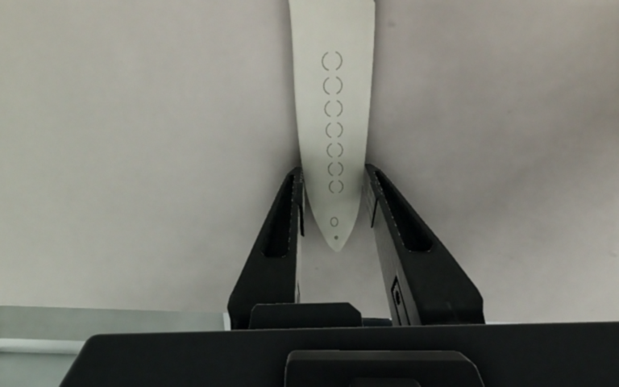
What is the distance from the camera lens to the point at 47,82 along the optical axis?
0.351 feet

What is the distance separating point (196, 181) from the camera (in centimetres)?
12.3

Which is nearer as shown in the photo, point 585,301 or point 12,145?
point 12,145

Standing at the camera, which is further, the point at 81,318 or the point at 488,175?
the point at 81,318

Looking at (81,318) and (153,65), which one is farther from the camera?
(81,318)

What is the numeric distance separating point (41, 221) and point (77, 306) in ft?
0.18

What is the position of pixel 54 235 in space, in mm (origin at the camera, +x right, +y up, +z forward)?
(-129, -21, 134)

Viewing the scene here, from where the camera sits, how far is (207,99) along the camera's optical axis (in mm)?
109

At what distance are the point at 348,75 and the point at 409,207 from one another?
0.05m

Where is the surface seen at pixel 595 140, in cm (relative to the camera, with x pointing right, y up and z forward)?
(12.4, 2.3, 11.5)

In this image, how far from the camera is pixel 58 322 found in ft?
0.86

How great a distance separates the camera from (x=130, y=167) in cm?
12.0

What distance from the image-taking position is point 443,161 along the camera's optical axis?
0.12m

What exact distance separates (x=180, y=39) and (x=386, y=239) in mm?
105

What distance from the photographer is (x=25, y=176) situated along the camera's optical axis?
122 millimetres

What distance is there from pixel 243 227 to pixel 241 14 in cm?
9.0

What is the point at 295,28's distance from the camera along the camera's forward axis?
3.68 inches
